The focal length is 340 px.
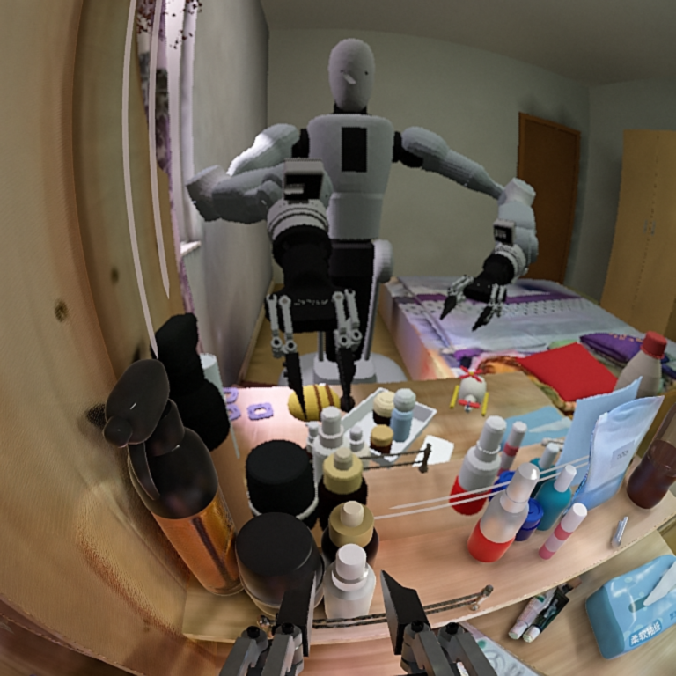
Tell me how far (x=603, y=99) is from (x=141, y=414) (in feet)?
0.98

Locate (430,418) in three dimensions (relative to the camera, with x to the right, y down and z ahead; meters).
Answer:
(0.059, 0.051, 0.204)

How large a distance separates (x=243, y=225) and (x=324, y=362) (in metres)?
0.08

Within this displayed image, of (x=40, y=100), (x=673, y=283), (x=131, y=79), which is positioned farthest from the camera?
(x=673, y=283)

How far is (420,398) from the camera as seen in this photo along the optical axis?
19.6 cm

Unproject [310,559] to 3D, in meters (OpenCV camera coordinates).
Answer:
(-0.018, 0.140, 0.182)

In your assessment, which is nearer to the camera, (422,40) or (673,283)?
(422,40)

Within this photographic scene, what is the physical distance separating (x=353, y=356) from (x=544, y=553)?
0.26 metres

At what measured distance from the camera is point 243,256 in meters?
0.15

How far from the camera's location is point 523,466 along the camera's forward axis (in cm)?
20.6

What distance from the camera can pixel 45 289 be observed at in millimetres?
108

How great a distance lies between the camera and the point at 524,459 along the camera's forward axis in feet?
0.79

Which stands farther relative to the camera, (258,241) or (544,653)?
(544,653)

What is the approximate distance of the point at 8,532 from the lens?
2.58 inches

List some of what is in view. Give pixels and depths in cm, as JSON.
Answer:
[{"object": "orange black pump bottle", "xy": [141, 409], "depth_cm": 12.6}, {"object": "dark green tube", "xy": [541, 623], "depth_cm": 21.9}, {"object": "blue tissue pack", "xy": [613, 599], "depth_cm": 19.7}, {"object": "red-based bottle", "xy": [501, 513], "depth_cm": 21.4}]

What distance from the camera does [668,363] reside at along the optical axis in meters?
0.22

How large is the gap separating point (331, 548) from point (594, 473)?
0.815 feet

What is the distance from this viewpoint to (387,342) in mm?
177
